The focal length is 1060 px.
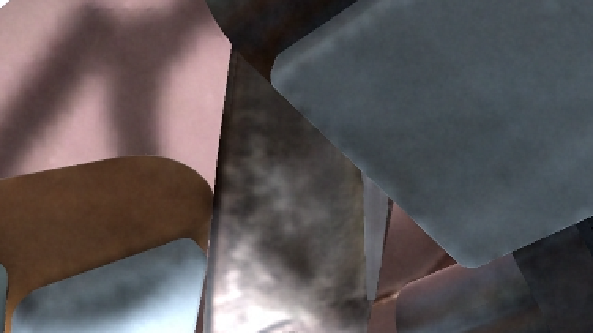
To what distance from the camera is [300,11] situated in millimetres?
71

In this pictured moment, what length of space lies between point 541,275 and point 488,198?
2.0cm

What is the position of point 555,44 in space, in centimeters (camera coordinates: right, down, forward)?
(1.6, -0.8, 6.6)

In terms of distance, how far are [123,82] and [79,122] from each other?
14mm

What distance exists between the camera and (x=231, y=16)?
7.3cm

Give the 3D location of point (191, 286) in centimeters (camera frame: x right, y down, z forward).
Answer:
(-1.2, 1.4, 12.4)

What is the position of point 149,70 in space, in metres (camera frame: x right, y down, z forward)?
(-0.029, -0.019, 0.212)

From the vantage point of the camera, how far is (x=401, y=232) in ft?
0.77

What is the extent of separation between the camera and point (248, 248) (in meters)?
0.13

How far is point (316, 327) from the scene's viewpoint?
137mm

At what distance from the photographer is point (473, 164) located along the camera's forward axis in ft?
0.24

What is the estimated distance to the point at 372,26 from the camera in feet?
0.22

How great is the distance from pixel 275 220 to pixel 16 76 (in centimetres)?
10.4

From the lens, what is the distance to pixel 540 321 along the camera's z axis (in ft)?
0.41

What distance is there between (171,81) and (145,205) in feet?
0.30

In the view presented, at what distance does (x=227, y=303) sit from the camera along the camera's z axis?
0.14 metres
